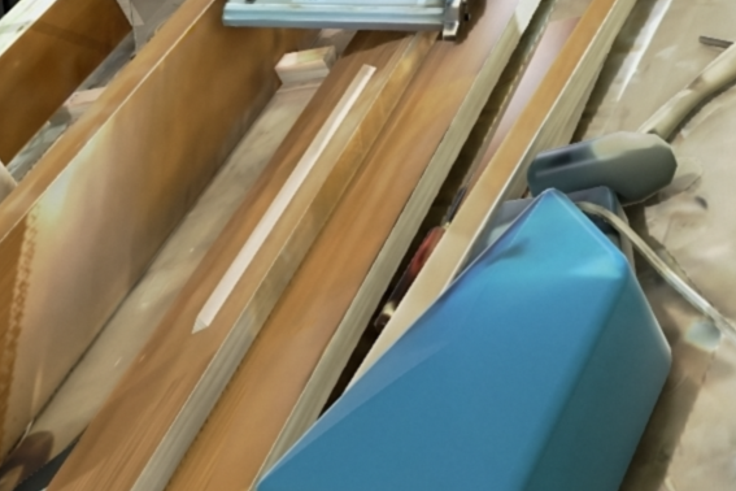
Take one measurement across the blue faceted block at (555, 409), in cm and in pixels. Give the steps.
Real span ~ 14.1 cm
Edges: (431, 304), (626, 470)
Apparent span = sqrt((626 - 431)**2 + (470 - 304)**2) = 256 px
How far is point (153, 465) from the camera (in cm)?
81.3
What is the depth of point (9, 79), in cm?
134.7
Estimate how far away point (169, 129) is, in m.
1.129
